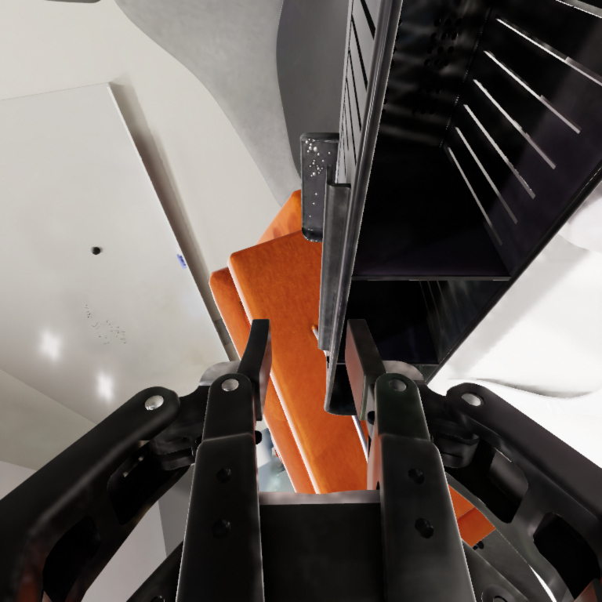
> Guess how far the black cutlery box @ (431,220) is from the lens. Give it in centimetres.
12.5 centimetres.
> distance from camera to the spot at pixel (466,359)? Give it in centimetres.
22.2 centimetres.
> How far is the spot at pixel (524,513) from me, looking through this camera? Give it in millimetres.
67 millimetres.
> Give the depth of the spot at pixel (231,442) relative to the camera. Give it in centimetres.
6.3 centimetres.
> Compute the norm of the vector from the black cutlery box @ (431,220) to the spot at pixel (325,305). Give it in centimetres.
6.3 centimetres.
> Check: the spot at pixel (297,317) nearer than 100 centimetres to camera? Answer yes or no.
Yes.
